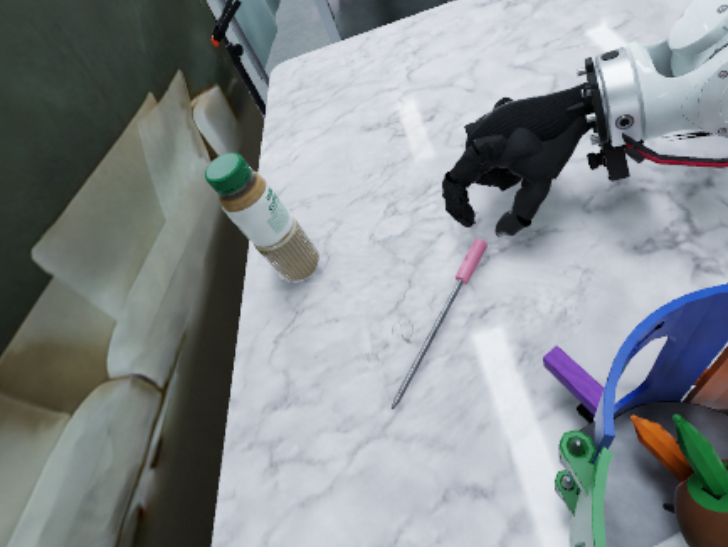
Q: Depth reading at the pink-handled metal rod at column 461, row 273?
Options: 43 cm | 26 cm | 16 cm
A: 43 cm
Q: what depth is the spot at column 167, row 371 at
Options: 40 cm | 24 cm | 67 cm | 14 cm
A: 67 cm
Q: Camera-to-purple l-shaped block at column 592, row 387 range?
Options: 15 cm | 21 cm | 42 cm | 30 cm
A: 30 cm
Q: Depth check: which is nearer the camera, the green-capped drink container at column 253, row 196 or the spot at column 56, row 505?
Options: the spot at column 56, row 505 | the green-capped drink container at column 253, row 196
A: the green-capped drink container at column 253, row 196
Q: Tell me how much more distant the spot at column 669, row 197 is than the spot at column 601, row 110.
Options: 24 cm | 12 cm | 17 cm | 9 cm
A: 9 cm
Q: Compute the depth of the spot at column 24, row 24 in camera coordinates.
Options: 10 cm | 94 cm | 45 cm | 21 cm
A: 45 cm
Q: Which has more distance from the camera: the spot at column 174, row 26 or the spot at column 137, row 95?
Options: the spot at column 137, row 95 | the spot at column 174, row 26
A: the spot at column 174, row 26
Q: How far is the pink-handled metal rod at column 461, row 273 to the purple l-shaped block at column 592, row 387?
Options: 69 cm | 16 cm | 26 cm | 43 cm
A: 16 cm
